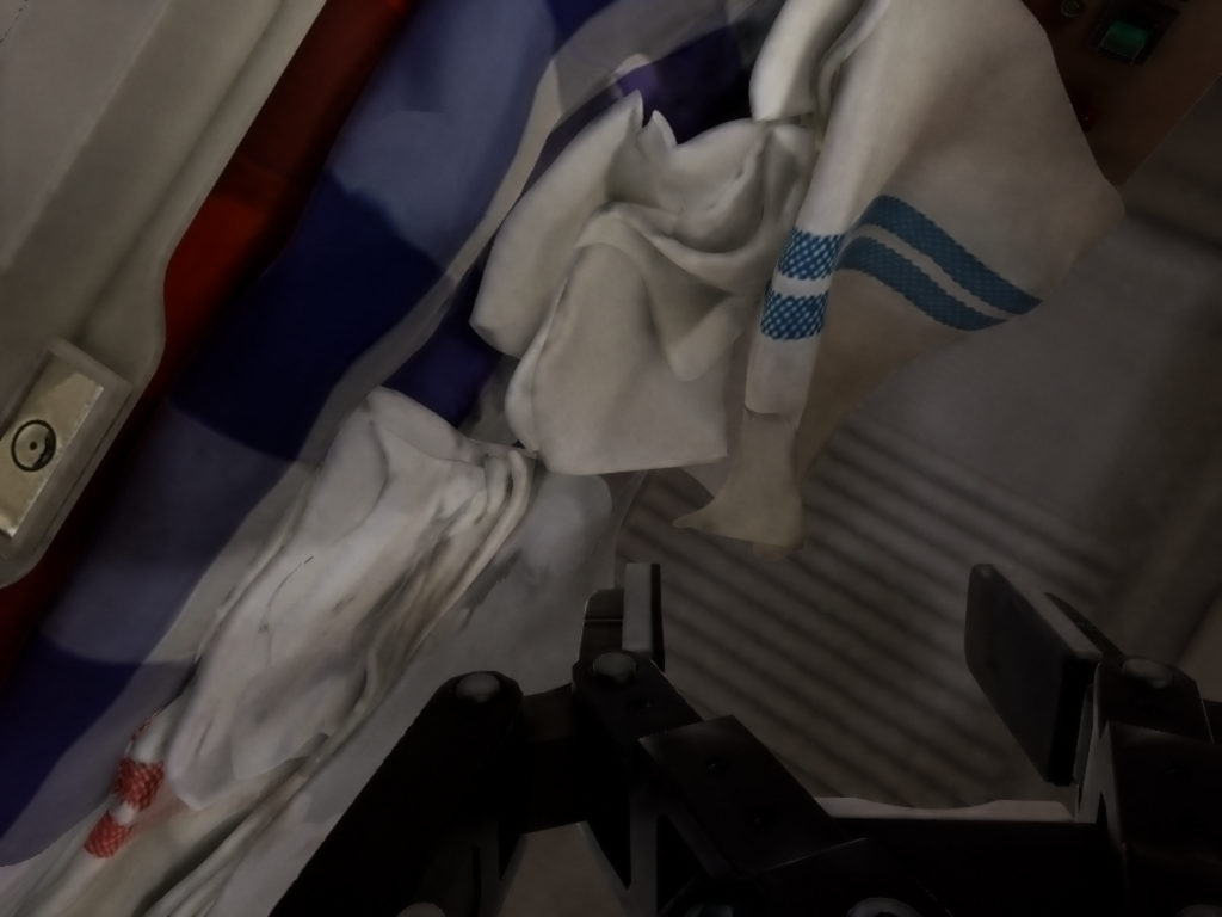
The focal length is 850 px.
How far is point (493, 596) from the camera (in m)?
0.241
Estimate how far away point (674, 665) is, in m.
0.354
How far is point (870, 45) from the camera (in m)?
0.178
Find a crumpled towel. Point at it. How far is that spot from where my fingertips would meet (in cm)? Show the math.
Where the fingertips would meet: pixel (804, 605), depth ≈ 16.8 cm
Crumpled towel: pixel (670, 274), depth ≈ 23.7 cm
Ahead = object depth − fingertip depth = 23.7 − 16.8 = 6.9 cm
Right of the fingertips ≈ -2.2 cm
Down from the fingertips ≈ -8.0 cm
Total distance = √(ahead² + right² + down²) = √(6.9² + (-2.2)² + (-8.0)²) = 10.8 cm
